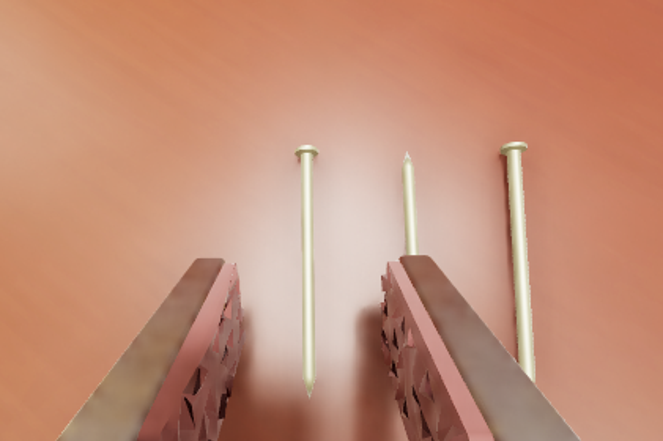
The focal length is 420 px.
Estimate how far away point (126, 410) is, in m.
0.04
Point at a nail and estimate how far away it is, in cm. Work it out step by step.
Position in the image: (309, 366)
Opposite edges: (306, 145), (306, 387)
Apparent span = 387 - 145 = 242 px
Real span ≈ 5.8 cm
Distance = focal length × real span / apparent span = 420 × 5.8 / 242 = 10.1 cm
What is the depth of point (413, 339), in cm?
5.2
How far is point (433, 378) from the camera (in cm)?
4.3
